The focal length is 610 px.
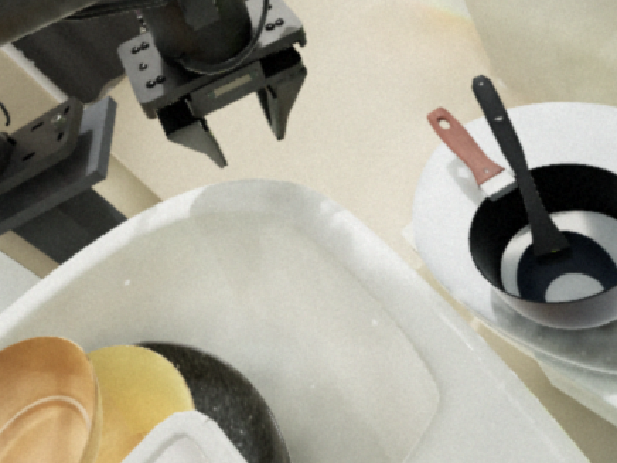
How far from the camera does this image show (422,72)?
5.490 ft

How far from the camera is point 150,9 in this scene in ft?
0.97

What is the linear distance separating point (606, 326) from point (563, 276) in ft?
0.22

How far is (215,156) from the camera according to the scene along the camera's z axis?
1.291 ft

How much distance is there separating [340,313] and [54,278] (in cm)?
22.0

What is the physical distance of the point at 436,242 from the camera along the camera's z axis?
89.1 centimetres

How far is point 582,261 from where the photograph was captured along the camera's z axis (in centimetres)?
76.1

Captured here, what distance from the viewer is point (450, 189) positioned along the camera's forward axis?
92.9 cm

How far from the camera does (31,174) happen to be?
0.48m

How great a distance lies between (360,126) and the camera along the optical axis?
5.498ft

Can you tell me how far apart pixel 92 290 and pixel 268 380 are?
0.14 meters

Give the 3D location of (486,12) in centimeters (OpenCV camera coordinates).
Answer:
(36.9, -47.0, 129.3)

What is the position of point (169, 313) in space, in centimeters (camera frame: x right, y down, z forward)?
(-10.9, 6.0, 47.1)
